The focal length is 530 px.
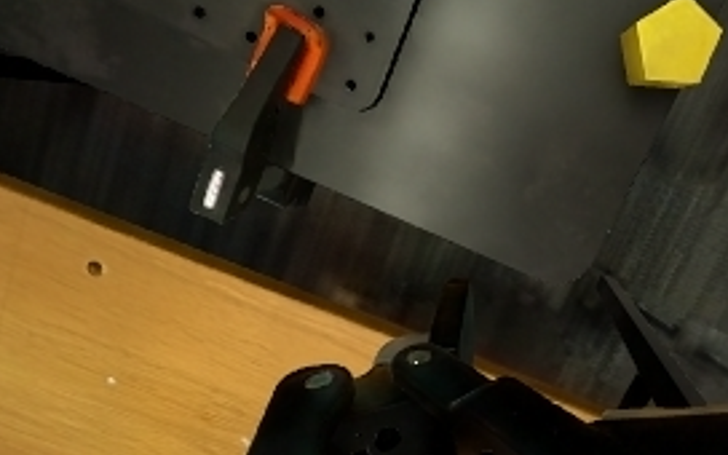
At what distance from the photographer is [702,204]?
0.875 meters

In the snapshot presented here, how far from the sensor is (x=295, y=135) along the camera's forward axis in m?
0.313

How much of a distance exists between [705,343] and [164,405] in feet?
3.239

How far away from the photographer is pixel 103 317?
0.363 metres

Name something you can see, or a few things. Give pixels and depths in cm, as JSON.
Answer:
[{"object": "yellow block", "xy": [689, 41], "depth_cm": 21.0}]

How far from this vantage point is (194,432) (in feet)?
1.198

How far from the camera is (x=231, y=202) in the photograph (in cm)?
28.2

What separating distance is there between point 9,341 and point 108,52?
177mm

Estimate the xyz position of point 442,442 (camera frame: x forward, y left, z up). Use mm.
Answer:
(108, -18, -45)

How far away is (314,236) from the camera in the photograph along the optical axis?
43.57 inches

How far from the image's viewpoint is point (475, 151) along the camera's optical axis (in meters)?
0.287

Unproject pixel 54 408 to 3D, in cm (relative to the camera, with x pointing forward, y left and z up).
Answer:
(38.5, 16.5, -11.0)

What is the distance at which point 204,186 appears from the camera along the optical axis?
28.2 centimetres
